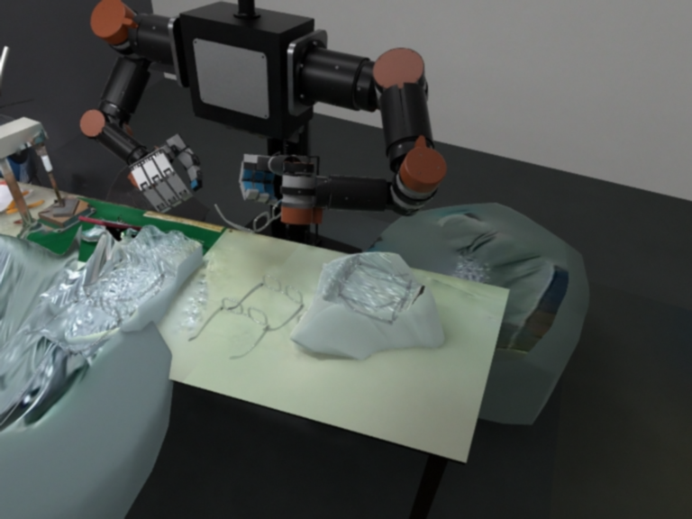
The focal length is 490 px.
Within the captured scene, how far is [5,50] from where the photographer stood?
3.999 ft

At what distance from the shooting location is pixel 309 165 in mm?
1033

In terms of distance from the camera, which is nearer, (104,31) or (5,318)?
(5,318)

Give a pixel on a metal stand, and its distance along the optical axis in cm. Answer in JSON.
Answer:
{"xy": [63, 221], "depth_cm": 141.4}

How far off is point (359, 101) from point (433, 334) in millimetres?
604

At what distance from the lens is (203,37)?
50.58 inches

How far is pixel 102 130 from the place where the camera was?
4.866ft

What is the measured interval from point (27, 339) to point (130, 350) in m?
0.228

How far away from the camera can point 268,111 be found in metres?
1.323

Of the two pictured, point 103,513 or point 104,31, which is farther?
point 104,31

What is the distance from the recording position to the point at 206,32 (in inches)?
50.09

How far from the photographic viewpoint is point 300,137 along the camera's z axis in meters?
1.642

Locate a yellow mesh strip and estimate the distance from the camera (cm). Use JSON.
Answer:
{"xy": [200, 225], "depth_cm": 147.8}

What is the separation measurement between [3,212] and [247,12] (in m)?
0.937

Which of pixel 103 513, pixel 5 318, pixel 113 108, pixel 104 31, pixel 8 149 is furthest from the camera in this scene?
pixel 113 108

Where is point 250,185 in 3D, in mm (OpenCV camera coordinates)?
(-252, -197, 1298)

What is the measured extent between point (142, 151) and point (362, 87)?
71.1 cm

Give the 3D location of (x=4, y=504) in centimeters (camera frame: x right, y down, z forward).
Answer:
(-51.9, 37.1, 74.4)

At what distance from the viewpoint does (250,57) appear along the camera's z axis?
4.105 ft
